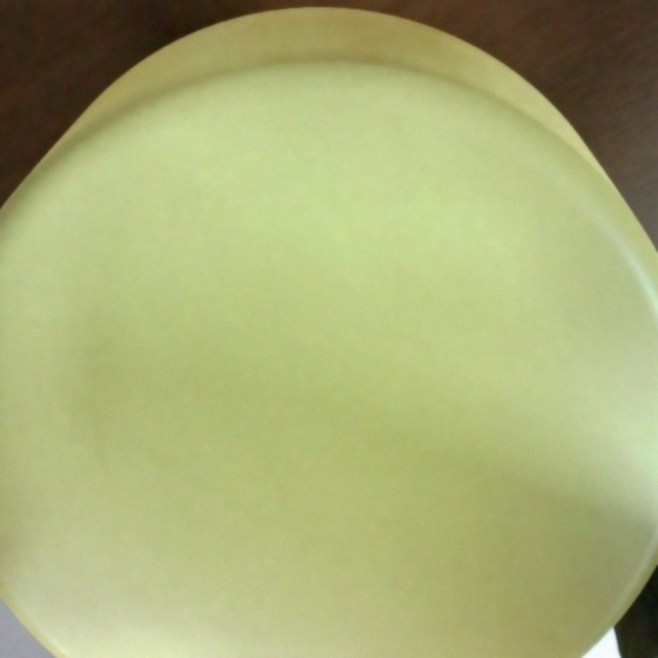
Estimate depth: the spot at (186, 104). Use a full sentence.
The photo places the spot at (186, 104) at a depth of 2.6in.

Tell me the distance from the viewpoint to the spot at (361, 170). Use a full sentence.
The distance from the camera to the spot at (361, 170) is 2.7in.

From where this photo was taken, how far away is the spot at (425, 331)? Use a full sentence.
The distance from the camera to the spot at (425, 331) comes out to 2.9in.

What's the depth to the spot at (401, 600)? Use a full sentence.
The distance between the lens and the spot at (401, 600) is 3.3in.

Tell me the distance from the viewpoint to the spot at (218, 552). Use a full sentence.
The camera sees the spot at (218, 552) at a depth of 3.2in.

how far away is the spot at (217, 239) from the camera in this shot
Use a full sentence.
The z-distance from the camera to the spot at (217, 239) is 2.8in.

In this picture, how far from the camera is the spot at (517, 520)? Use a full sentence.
The estimated depth of the spot at (517, 520) from the camera is 3.2in.

